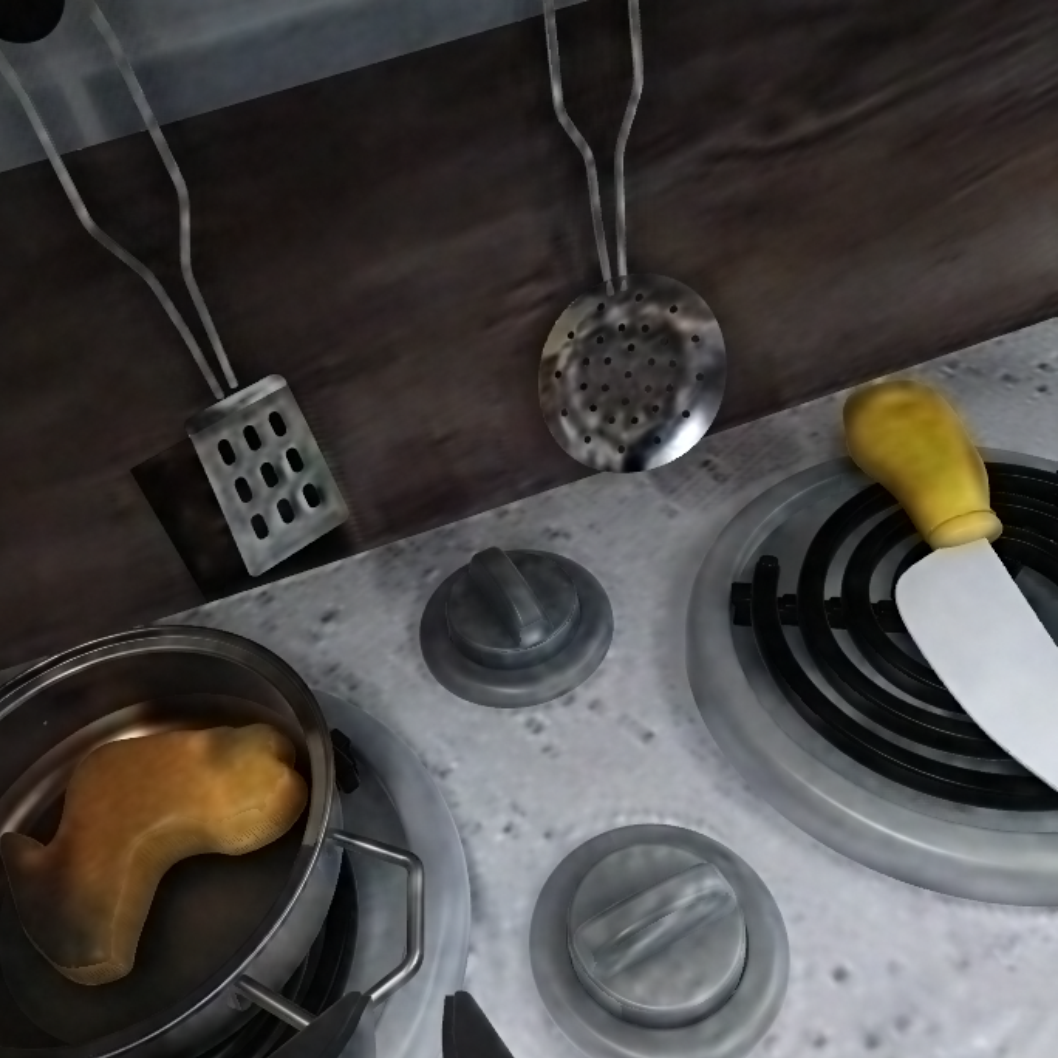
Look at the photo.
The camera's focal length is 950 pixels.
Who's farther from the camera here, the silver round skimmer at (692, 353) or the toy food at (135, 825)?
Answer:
the silver round skimmer
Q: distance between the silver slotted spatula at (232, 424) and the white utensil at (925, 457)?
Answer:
about 17.3 centimeters
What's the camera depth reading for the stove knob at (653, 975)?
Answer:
about 18.8 centimeters
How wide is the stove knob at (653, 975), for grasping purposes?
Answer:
about 3.5 centimeters
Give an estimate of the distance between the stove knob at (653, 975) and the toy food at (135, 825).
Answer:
about 11.0 centimeters
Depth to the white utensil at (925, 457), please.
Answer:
about 23.9 centimeters
